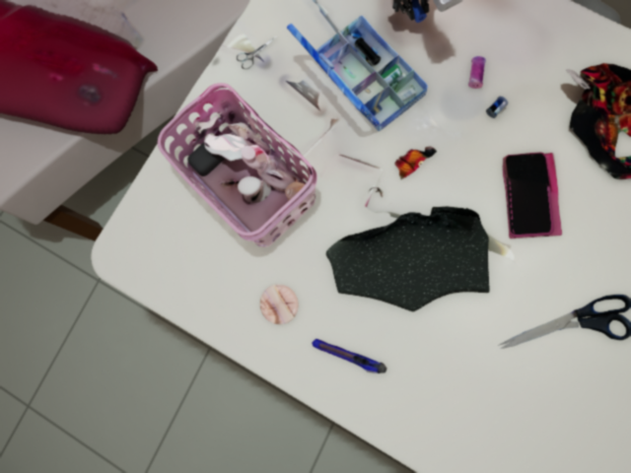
The vector from the black speckled cloth at pixel (434,266) to the pink plastic basket at pixel (228,110) has a length of 455 mm.
In camera coordinates, the patterned cloth at pixel (601,111) has a depth of 907 mm.
From the lens, the blue organizer box at pixel (372,87) is about 990 mm away.
From the look of it, the black speckled cloth at pixel (434,266) is 867 mm from the camera.
The range from the camera to the phone at pixel (539,186) is 904 mm.
The z-distance from the camera to the pink disc at pixel (277,299) is 917 mm.
The depth of the pink plastic basket at pixel (228,110) is 942 mm.
